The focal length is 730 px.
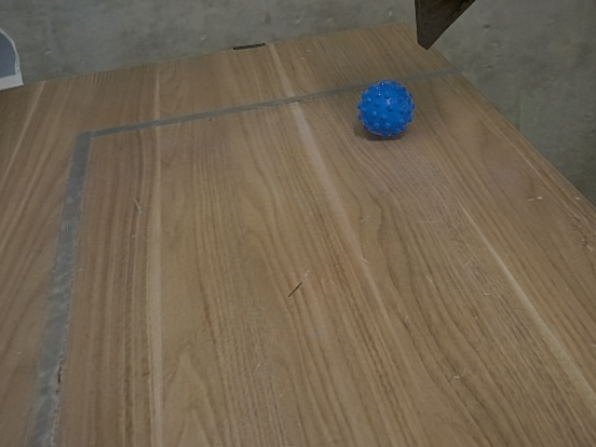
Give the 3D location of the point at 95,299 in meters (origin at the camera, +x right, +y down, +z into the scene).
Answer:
(-0.171, 0.064, 0.616)

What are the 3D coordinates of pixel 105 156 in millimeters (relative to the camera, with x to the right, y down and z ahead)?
(-224, -79, 844)

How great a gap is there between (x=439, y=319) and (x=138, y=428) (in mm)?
231

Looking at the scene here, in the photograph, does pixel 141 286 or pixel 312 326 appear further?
pixel 141 286

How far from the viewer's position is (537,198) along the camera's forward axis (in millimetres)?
673

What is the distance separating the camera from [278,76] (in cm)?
99.3

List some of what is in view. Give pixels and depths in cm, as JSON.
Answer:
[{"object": "blue spiky ball", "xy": [392, 100], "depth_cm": 77.2}]

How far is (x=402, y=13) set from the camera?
3.686 ft

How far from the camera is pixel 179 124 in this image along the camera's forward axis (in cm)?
89.4

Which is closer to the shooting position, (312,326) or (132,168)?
(312,326)

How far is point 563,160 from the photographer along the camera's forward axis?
1306 millimetres

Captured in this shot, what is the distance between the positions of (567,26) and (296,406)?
3.018 ft

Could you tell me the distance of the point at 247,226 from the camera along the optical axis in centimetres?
68.6

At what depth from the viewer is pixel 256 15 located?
1.093 m

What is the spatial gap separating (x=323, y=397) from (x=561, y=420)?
0.500ft

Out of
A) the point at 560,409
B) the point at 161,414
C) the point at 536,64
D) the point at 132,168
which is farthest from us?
the point at 536,64

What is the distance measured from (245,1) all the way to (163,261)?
565mm

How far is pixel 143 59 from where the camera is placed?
1104 millimetres
